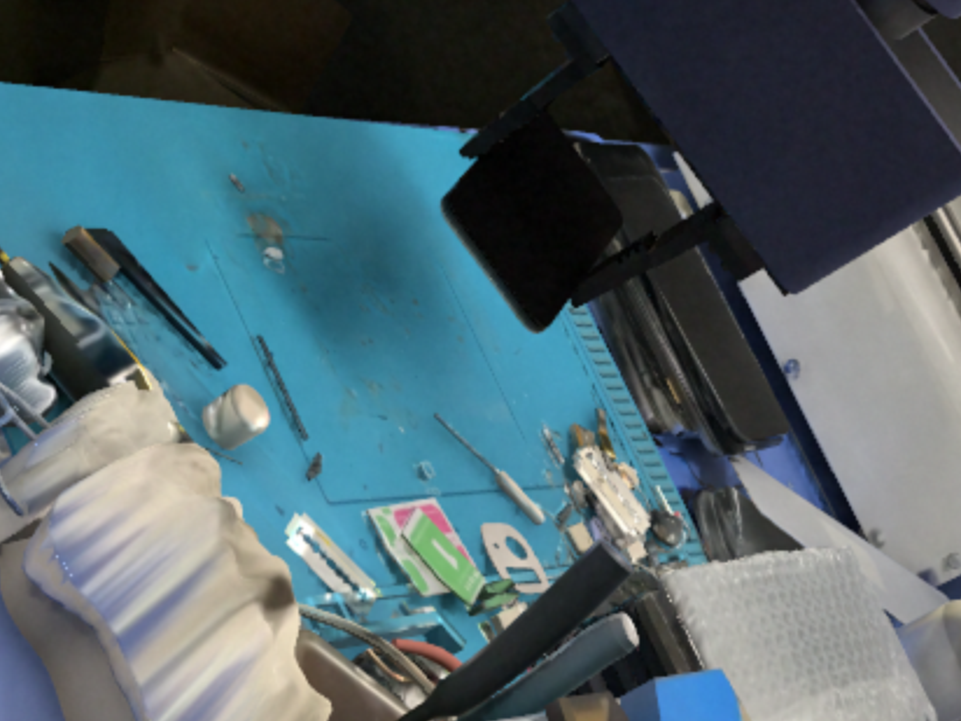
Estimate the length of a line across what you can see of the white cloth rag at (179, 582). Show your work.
Physical size ≈ 7.8 cm
Endpoints: (35, 650), (260, 545)
Apparent size = √((260 − 35)² + (650 − 545)²) = 248 px
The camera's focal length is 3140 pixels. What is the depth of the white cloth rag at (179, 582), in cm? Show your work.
Depth = focal length × physical size / apparent size = 3140 × 7.8 / 248 = 98.8 cm
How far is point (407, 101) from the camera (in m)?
3.089
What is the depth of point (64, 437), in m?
0.983
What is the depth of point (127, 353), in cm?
102.0
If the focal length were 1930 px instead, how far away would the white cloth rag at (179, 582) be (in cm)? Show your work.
Depth = focal length × physical size / apparent size = 1930 × 7.8 / 248 = 60.7 cm
